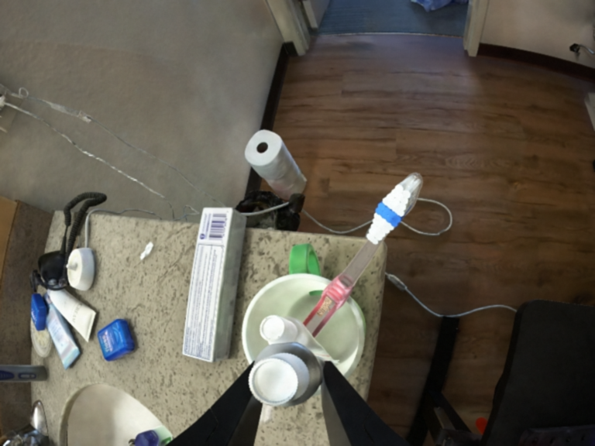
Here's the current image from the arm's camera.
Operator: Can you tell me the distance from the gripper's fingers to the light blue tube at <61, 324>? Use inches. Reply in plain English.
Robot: approx 16.2 inches
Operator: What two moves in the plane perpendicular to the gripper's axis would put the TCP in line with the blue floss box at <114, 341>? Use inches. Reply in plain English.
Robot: The in-plane displacement from the gripper axis to the blue floss box at <114, 341> amounts to 8.4 inches to the left and 5.4 inches down.
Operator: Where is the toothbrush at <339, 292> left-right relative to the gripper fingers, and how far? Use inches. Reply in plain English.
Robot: Estimate: 0.9 inches to the right.
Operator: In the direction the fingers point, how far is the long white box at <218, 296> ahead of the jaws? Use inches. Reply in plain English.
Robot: 4.9 inches from the fingertips.
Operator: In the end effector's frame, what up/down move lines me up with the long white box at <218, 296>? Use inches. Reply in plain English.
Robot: In the tool frame, the vertical correction needed to align with the long white box at <218, 296> is 2.3 inches down.
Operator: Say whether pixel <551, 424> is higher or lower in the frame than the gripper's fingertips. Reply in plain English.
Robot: Pixel <551, 424> is lower in the frame.
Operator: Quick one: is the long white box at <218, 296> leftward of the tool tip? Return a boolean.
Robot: true
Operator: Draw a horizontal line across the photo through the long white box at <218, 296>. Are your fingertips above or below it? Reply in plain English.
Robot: In the photo, the fingertips are below the long white box at <218, 296>.
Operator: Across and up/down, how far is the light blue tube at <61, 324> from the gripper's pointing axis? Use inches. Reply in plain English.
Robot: It's 13.6 inches to the left and 6.4 inches down.
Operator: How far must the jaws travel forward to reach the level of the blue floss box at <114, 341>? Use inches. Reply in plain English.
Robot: Something like 5.0 inches.
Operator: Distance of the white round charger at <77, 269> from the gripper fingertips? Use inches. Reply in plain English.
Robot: About 14.4 inches.
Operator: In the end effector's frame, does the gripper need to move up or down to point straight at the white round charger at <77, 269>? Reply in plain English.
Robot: In the gripper's own frame, the vertical direction toward the white round charger at <77, 269> is down.
